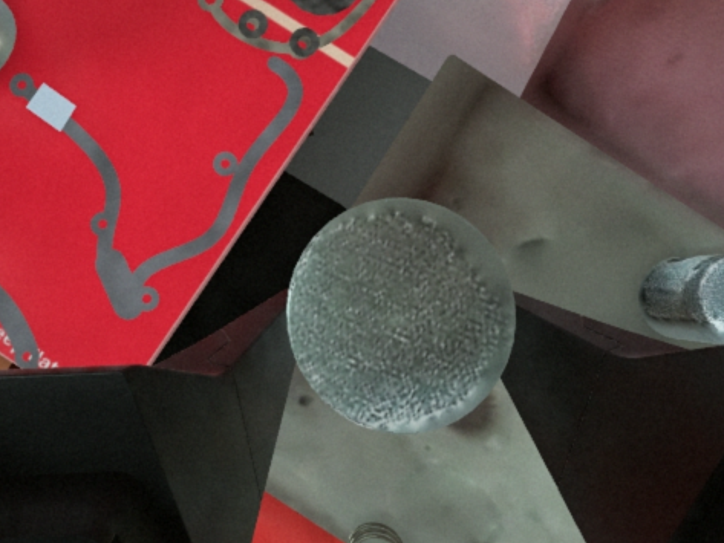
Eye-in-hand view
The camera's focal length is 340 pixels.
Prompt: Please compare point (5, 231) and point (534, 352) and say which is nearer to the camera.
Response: Going with point (534, 352).

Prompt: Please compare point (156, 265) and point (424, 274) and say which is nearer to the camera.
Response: Going with point (424, 274).

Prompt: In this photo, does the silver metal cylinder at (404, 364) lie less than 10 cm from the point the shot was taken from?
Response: yes

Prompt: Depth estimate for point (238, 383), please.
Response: I'd estimate 6.0 cm.

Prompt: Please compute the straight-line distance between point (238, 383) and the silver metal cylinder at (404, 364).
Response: Around 3.7 cm.

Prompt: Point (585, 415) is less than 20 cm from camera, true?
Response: yes

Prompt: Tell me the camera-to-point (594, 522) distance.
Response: 6.6 cm from the camera.

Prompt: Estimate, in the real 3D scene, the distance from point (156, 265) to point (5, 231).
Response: Roughly 8.2 cm in a straight line.

